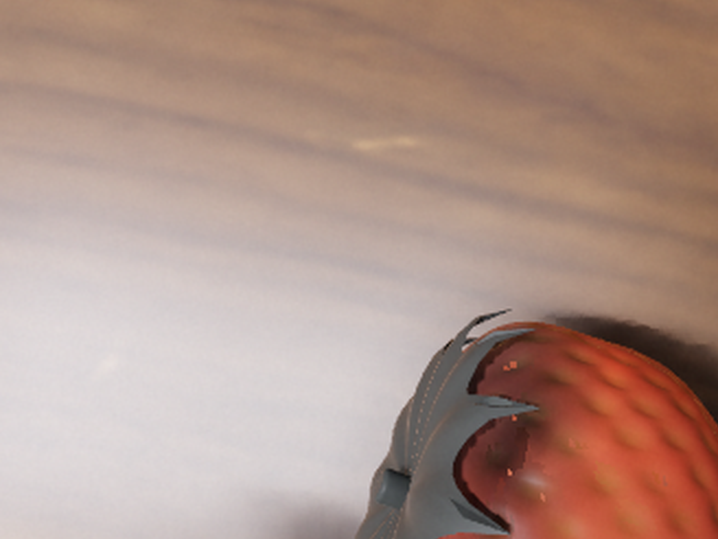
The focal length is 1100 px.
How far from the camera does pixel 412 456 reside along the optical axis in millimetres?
120

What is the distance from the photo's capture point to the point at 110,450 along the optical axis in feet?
0.498

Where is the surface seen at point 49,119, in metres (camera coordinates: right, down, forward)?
(-0.042, -0.021, 0.157)

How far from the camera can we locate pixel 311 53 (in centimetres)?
15.1

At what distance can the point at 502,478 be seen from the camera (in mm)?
101

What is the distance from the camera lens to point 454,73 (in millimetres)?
148

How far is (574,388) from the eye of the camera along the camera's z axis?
0.106 meters

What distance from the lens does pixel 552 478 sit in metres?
0.100

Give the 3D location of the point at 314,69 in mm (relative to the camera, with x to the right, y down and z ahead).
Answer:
(-6, -28, 151)

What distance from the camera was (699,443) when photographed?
0.107m

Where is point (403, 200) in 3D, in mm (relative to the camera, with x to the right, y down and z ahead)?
(6, -9, 148)

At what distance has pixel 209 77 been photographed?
153 mm
